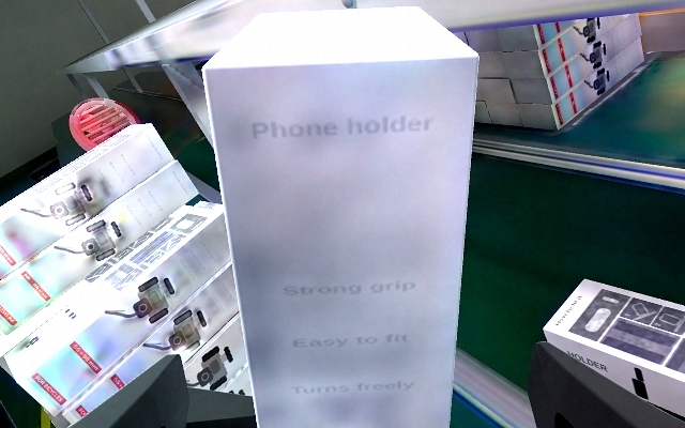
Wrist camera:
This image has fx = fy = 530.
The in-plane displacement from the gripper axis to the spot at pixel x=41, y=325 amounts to 248mm left and 196mm down.
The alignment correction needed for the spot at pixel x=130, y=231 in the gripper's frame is 200mm left and 158mm down.
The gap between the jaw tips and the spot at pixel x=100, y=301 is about 366mm.
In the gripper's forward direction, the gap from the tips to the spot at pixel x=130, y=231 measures 353mm.
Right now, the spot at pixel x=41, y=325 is 411mm from the gripper tips.
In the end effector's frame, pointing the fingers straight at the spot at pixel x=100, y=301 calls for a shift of 194mm left and 171mm down.
